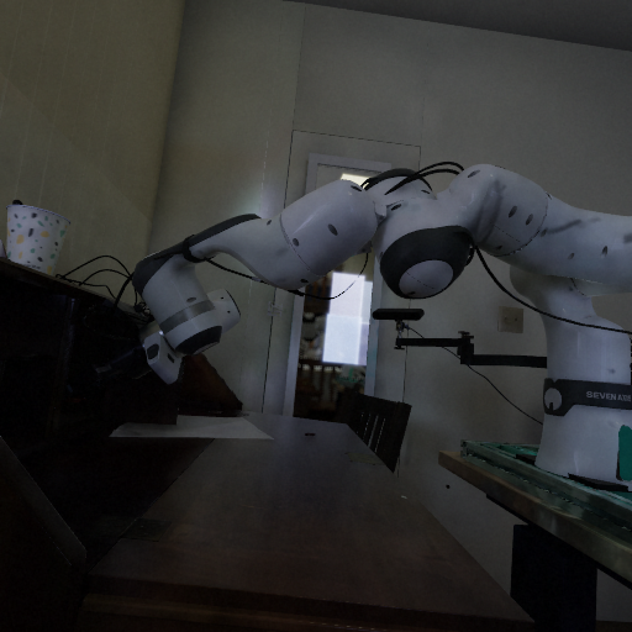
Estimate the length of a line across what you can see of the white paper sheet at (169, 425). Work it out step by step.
Real size ≈ 28.8 cm
Endpoints: (121, 425), (256, 427)
Apparent size = √((256 − 121)² + (427 − 425)²) = 135 px
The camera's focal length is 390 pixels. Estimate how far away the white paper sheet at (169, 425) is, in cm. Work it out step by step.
Depth = focal length × real size ÷ apparent size = 390 × 28.8 ÷ 135 = 83.2 cm
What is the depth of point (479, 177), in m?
0.501
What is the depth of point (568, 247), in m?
0.547
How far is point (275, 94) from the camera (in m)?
1.846
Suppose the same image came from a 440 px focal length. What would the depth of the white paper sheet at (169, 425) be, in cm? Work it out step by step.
Depth = focal length × real size ÷ apparent size = 440 × 28.8 ÷ 135 = 93.9 cm
